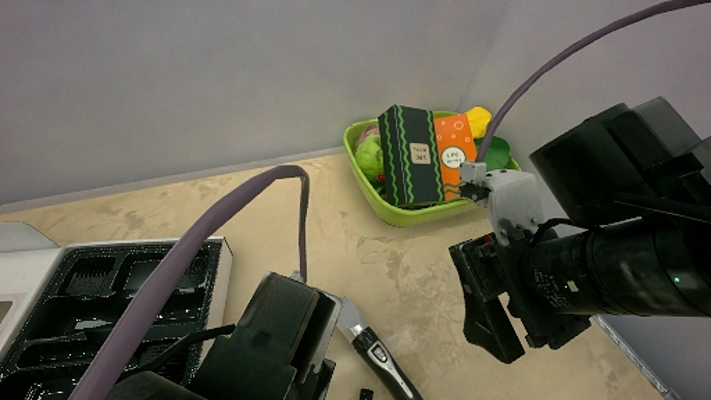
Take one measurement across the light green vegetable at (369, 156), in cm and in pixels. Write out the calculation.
True size: about 5.3 cm
Opposite edges: (355, 159), (382, 155)
Apparent size = sqrt((382 - 355)^2 + (159 - 155)^2) = 27 px
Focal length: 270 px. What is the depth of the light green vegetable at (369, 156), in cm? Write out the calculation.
Depth = focal length * true size / apparent size = 270 * 5.3 / 27 = 53.0 cm
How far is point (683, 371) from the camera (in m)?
0.429
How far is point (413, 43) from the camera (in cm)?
54.3
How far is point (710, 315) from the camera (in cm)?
13.4
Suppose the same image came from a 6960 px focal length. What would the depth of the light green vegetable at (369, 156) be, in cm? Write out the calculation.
Depth = focal length * true size / apparent size = 6960 * 5.3 / 27 = 1366.2 cm
